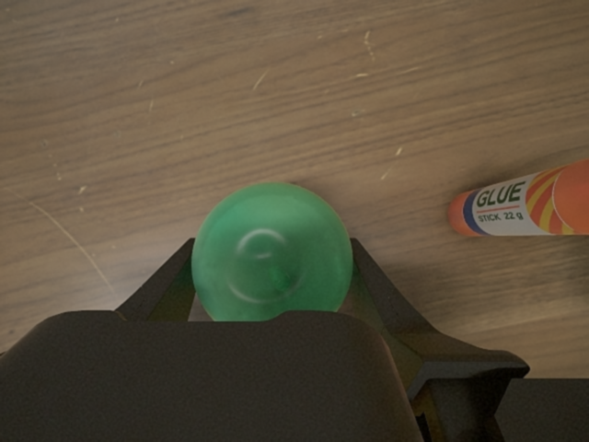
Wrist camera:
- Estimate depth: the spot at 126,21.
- 0.199 m
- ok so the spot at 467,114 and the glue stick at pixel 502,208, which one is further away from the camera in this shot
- the spot at 467,114
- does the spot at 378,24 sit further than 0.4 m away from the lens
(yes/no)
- no
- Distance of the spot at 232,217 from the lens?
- 0.123 m
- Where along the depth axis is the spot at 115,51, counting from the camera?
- 0.198 m
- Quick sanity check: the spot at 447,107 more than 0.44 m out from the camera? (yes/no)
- no
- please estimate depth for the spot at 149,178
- 0.193 m
